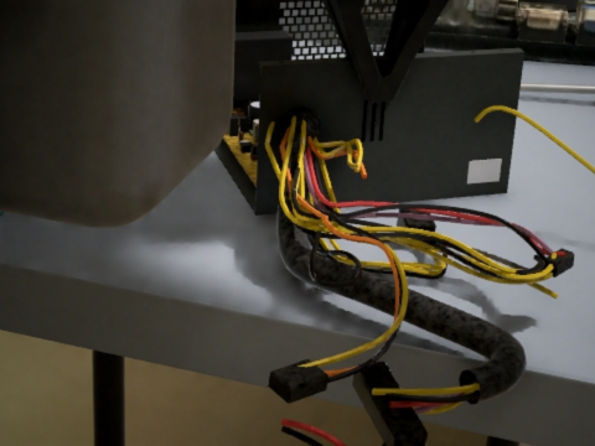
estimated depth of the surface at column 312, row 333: 62.4 centimeters
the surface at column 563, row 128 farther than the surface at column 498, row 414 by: 25.6 centimeters
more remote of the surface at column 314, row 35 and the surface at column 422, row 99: the surface at column 314, row 35
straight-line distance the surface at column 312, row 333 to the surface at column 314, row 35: 43.6 centimeters
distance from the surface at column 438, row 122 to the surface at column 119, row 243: 18.4 centimeters
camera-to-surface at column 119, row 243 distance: 68.8 centimeters
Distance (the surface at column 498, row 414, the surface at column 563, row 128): 30.6 centimeters
